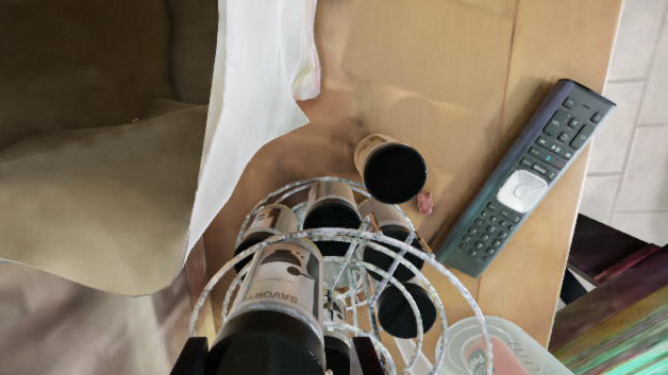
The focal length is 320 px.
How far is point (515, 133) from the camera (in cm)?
29.9
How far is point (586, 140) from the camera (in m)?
0.27
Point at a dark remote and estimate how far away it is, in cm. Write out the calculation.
Position in the image: (545, 140)
Edges: (501, 162), (544, 195)
Size in the image = √((544 − 501)² + (195 − 162)²) = 54 px
Actual size ≈ 4.7 cm
Distance from the camera = focal length × actual size / size in the image = 320 × 4.7 / 54 = 27.9 cm
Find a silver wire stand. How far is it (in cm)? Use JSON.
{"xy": [335, 276], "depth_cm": 20.5}
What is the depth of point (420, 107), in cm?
30.0
